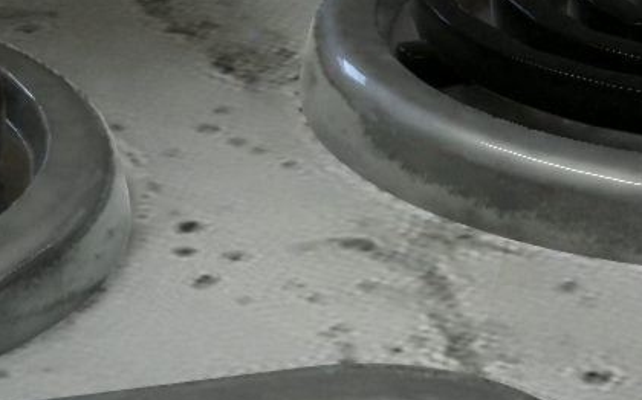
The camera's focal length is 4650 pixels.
The nearer to the camera, of the point at (314, 3) and the point at (32, 300), is the point at (32, 300).
The distance from the camera to the point at (454, 150) comes out to 640 mm.
The estimated depth of the point at (242, 205) from the camera is 646 mm.
The point at (161, 325) is at a depth of 609 mm.
In the real scene, the point at (314, 3) and the point at (242, 205) are separated by 81 mm, point to point.
